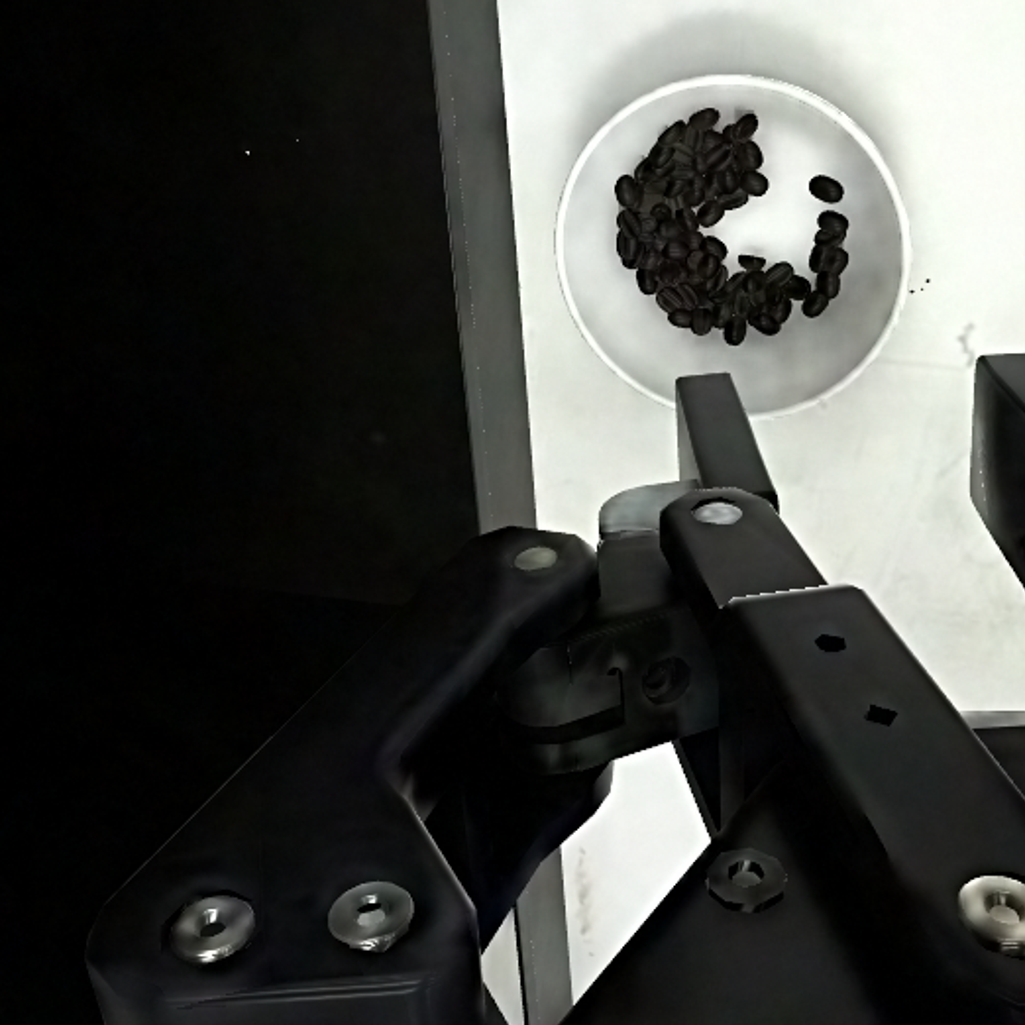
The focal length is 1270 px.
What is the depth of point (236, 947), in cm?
7.8
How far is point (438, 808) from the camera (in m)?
0.104
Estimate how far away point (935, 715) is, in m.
0.086
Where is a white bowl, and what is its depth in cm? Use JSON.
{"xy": [593, 271], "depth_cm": 44.9}
